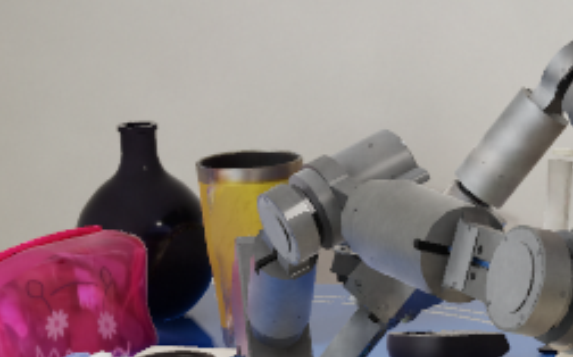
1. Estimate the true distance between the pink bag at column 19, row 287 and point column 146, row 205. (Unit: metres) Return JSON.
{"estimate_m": 0.22}
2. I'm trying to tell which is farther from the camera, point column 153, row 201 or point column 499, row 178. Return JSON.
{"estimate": "point column 153, row 201"}
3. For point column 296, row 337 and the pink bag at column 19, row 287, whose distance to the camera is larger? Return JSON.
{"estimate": "pink bag at column 19, row 287"}
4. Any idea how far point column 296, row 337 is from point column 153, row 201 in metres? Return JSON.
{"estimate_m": 0.67}
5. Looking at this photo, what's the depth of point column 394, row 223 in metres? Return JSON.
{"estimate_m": 1.80}
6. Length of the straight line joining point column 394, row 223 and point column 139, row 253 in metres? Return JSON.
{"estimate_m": 0.81}
